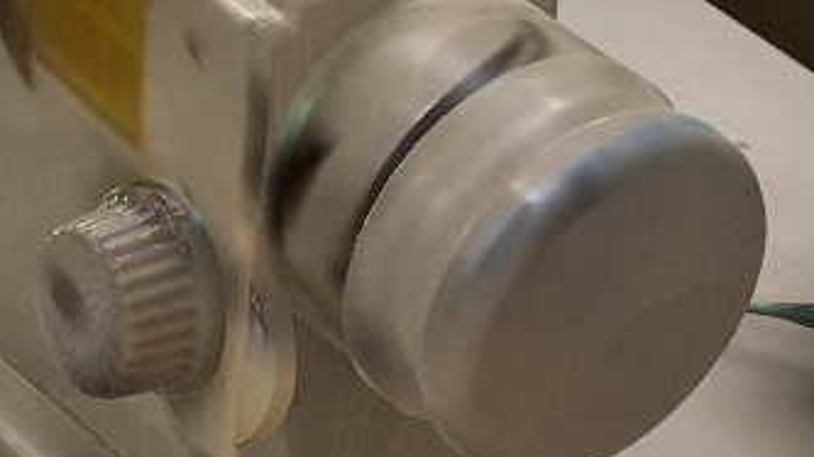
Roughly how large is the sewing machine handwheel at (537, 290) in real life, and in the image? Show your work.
Actual span ≈ 8.7 cm
Opposite edges: (435, 429), (674, 106)
Span in pixels = √((674 − 435)² + (429 − 106)²) = 402 px
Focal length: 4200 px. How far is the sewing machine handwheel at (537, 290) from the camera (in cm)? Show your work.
Depth = focal length × actual span ÷ span in pixels = 4200 × 8.7 ÷ 402 = 90.9 cm
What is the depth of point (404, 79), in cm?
92.3
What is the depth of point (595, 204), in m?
0.897
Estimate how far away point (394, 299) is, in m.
0.909
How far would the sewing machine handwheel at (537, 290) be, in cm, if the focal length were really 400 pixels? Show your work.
Depth = focal length × actual span ÷ span in pixels = 400 × 8.7 ÷ 402 = 8.7 cm
